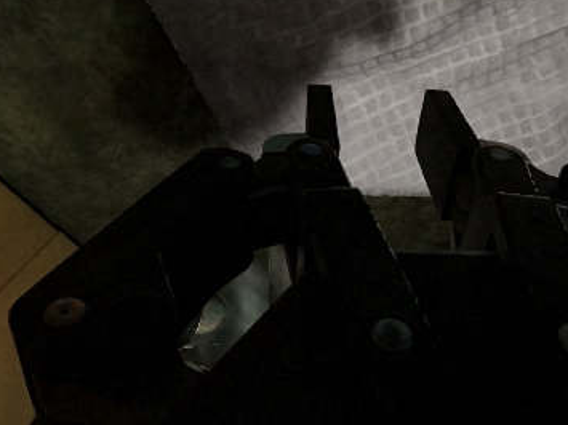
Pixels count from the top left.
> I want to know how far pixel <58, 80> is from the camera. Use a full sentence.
Pixel <58, 80> lies at roughly 39.6 cm from the camera.
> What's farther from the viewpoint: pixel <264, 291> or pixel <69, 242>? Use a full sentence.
Of pixel <264, 291> and pixel <69, 242>, the more distant from the viewpoint is pixel <69, 242>.
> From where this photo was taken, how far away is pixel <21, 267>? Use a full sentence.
In this image, the depth of pixel <21, 267> is roughly 45.7 cm.
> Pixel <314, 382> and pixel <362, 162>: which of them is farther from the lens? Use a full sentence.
Of pixel <314, 382> and pixel <362, 162>, the one with the larger depth is pixel <362, 162>.
